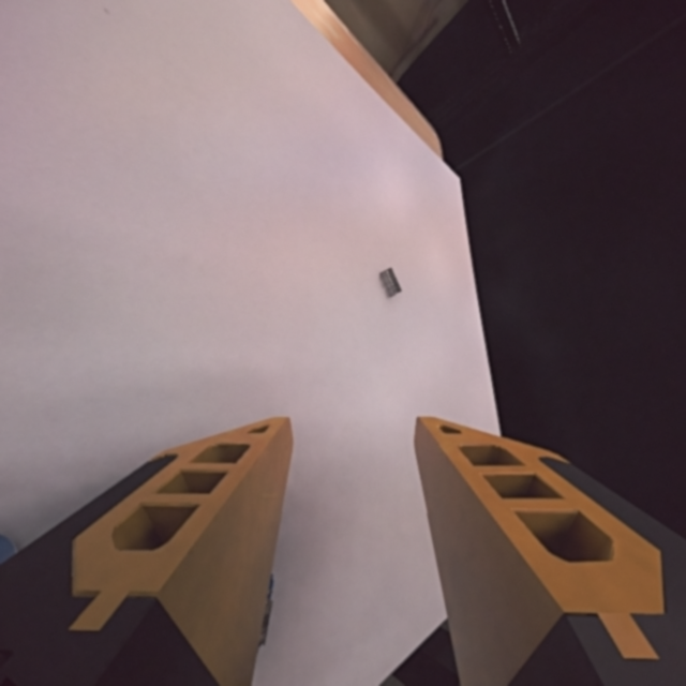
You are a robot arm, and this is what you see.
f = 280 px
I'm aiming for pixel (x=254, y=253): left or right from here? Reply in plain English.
It's left for pixel (x=254, y=253).
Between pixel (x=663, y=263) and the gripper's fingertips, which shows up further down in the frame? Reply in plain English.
The gripper's fingertips are further down in the frame.
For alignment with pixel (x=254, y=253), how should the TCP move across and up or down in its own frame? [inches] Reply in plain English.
You'd move 2.3 inches left and 1.6 inches up.
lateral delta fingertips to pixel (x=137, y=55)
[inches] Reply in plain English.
I'd say 4.4 inches left.
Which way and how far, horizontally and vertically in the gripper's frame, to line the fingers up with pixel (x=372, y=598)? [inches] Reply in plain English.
Go 0.6 inches right and 5.9 inches down.
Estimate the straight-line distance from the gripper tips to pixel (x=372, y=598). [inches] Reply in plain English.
Roughly 5.9 inches.
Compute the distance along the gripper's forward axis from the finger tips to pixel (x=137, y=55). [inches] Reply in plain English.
4.9 inches in the pointing direction.
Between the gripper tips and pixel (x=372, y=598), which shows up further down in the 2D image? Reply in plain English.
In the 2D image, pixel (x=372, y=598) appears further down.
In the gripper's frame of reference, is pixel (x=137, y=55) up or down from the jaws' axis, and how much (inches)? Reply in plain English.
Looks like 5.3 inches up.
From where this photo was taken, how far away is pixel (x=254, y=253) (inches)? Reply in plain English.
6.6 inches, roughly.
